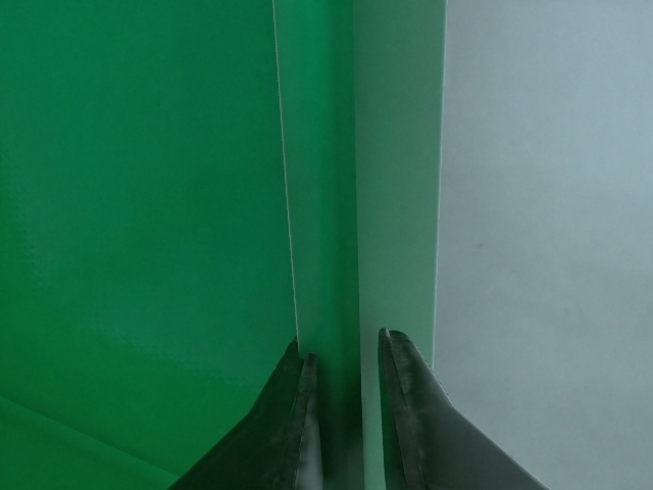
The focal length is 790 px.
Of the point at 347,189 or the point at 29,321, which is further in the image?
the point at 29,321

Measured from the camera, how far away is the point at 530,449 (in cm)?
34.0

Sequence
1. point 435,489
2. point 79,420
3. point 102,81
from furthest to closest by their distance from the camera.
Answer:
1. point 79,420
2. point 102,81
3. point 435,489

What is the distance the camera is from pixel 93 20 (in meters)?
0.198

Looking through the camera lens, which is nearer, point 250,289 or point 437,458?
point 437,458

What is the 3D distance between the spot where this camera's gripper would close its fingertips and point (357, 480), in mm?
29

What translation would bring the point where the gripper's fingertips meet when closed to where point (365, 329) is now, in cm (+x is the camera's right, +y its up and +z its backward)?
(0.3, -0.3, -1.0)

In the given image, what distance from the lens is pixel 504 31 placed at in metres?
0.272

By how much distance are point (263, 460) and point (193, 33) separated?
12.4 centimetres

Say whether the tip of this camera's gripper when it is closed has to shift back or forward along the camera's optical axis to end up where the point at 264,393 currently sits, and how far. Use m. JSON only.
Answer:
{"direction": "back", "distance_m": 0.027}

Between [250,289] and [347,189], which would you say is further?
[250,289]

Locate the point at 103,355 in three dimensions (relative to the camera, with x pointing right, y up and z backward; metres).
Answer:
(-0.076, -0.038, -0.270)

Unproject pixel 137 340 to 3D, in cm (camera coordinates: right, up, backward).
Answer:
(-6.1, -3.1, -25.5)

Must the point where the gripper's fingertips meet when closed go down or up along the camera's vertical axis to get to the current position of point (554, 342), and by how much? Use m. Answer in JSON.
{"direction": "down", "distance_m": 0.026}

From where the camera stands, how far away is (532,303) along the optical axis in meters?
0.310

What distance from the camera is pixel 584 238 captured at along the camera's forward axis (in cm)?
28.9

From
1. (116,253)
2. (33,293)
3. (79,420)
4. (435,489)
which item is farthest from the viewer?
(79,420)

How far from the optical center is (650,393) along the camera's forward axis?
0.303 m

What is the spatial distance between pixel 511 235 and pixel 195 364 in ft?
0.433

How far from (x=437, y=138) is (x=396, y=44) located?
0.032 m

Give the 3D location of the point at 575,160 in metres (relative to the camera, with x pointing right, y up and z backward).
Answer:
(0.088, 0.030, -0.279)

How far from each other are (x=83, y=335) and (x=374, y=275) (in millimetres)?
157

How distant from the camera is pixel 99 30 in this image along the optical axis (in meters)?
0.198

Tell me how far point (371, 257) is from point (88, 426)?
0.645ft

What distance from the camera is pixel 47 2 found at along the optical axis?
20.3 centimetres

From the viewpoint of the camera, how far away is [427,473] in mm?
84

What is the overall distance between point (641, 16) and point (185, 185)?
154 mm
